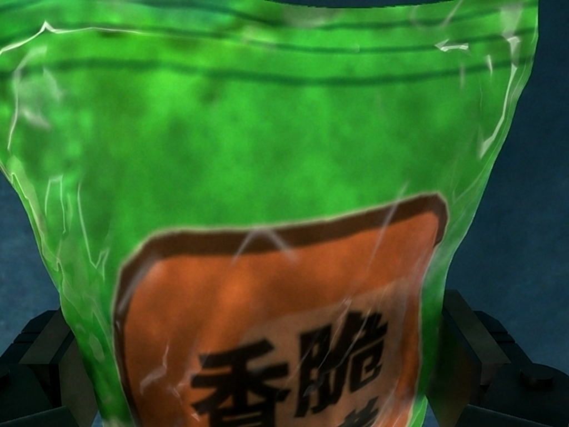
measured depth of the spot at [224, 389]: 104 mm
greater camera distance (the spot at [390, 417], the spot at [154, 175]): the spot at [390, 417]
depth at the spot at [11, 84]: 112 mm
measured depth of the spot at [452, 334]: 126 mm
